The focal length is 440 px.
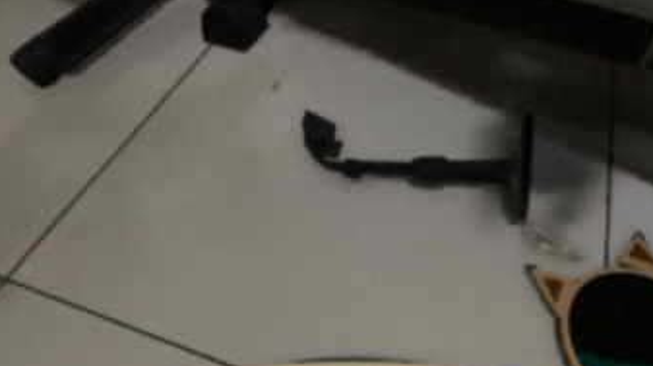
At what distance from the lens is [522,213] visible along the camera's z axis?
439 millimetres

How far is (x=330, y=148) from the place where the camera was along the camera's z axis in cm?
56.6

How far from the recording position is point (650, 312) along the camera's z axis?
39.4 cm

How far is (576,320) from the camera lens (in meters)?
0.394

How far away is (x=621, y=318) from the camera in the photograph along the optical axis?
15.45 inches

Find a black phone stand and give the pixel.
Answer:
(431, 171)

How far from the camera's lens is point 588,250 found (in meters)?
0.453

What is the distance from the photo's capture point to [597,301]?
40.5cm
